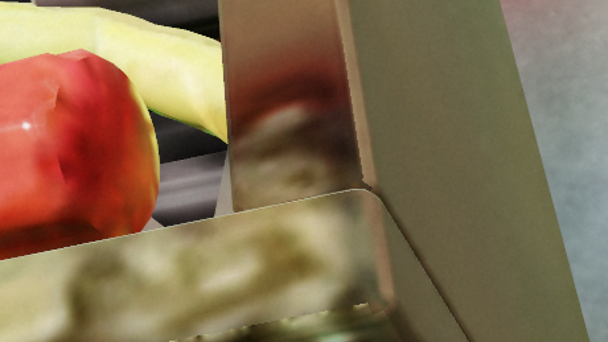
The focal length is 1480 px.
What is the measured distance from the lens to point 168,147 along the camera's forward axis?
26.6cm

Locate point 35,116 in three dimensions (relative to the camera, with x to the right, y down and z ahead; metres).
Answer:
(-0.033, -0.007, 0.185)

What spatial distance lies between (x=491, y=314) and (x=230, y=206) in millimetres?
87

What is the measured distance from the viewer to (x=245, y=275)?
0.405 ft

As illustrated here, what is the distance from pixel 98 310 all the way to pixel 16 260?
1.1cm

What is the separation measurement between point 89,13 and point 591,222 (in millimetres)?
654

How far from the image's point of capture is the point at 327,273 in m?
0.122

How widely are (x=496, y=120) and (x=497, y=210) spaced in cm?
3.4

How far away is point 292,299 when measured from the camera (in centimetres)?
12.1

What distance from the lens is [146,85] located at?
0.781 feet

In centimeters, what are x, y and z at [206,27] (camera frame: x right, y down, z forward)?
(-1.7, -2.5, 25.7)

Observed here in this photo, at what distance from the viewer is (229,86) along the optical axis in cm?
14.1

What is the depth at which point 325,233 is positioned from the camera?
12.4 cm

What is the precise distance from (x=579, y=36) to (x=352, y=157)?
2.814ft

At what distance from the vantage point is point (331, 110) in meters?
0.136

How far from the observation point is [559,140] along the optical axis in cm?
91.7

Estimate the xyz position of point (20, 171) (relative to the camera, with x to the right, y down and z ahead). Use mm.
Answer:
(-35, 0, 186)
